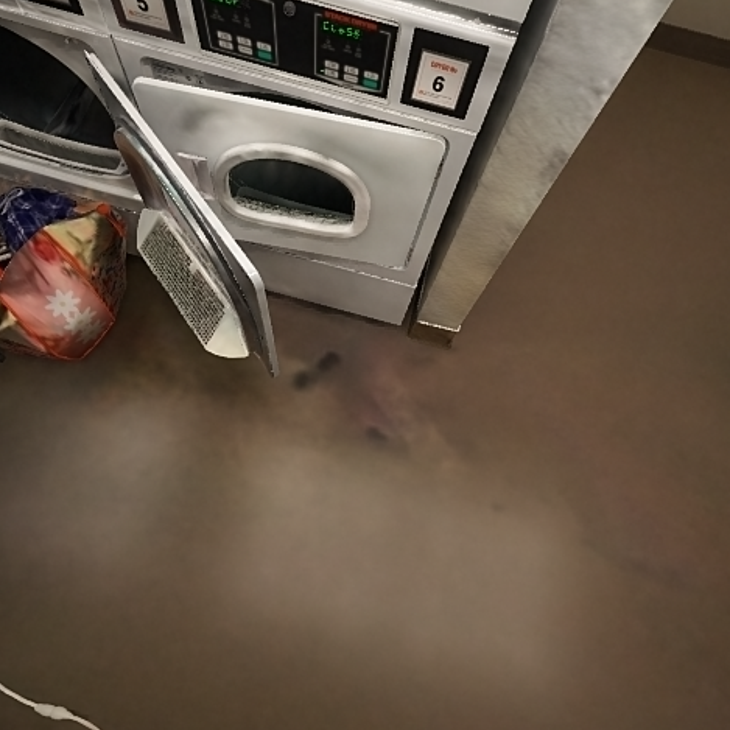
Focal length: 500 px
In terms of distance from the camera, by what margin does pixel (53, 456) exceed the dryer door at (324, 186)?
A: 0.43 m
B: 0.69 m
C: 1.12 m
Answer:
A
Looking at this photo, what's the depth of the laundry bag at (59, 308)?
A: 3.43 m
B: 2.18 m
C: 0.88 m
D: 1.38 m
Answer:
D
How far are the laundry bag at (59, 308) and pixel (461, 509) from each other?
A: 1.28 m
B: 2.49 m
Answer:
A
Pixel (461, 509): less than 2.2 m from camera?
A: No
B: Yes
Answer:
B
quick q: pixel (410, 268) farther from cam than pixel (407, 491)?
A: Yes
B: No
Answer:
B
Give me the direct distance from pixel (322, 687) to the dryer door at (324, 186).
A: 1.25 m
B: 0.88 m
Answer:
A
the depth at pixel (322, 687)?
A: 5.92 m
B: 12.32 m
C: 2.85 m
D: 1.37 m
Answer:
D
